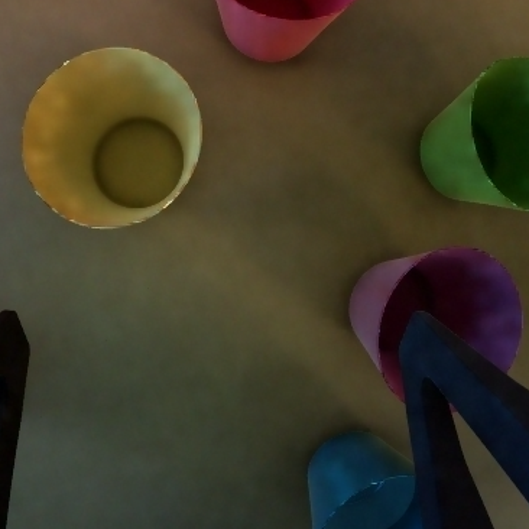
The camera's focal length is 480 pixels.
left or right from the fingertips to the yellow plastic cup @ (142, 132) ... left
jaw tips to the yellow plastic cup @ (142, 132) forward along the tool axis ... 17.6 cm
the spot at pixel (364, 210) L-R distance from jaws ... right: 8.7 cm
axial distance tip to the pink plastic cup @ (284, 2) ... 22.6 cm
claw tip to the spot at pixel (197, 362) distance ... 17.2 cm
